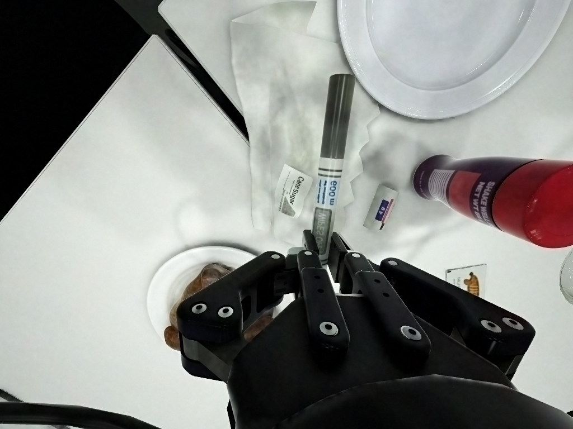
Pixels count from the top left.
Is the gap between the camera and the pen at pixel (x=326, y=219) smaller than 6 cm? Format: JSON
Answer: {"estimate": false}
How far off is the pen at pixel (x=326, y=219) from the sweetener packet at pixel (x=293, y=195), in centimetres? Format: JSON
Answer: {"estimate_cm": 9.1}
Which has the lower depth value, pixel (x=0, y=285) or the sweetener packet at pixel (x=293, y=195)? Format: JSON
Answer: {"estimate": "sweetener packet at pixel (x=293, y=195)"}
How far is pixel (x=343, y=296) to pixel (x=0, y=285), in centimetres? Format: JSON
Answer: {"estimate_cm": 43.8}
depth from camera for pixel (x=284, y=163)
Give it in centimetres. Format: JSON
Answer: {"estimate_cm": 22.8}
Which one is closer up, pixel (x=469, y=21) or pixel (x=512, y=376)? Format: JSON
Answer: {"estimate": "pixel (x=512, y=376)"}
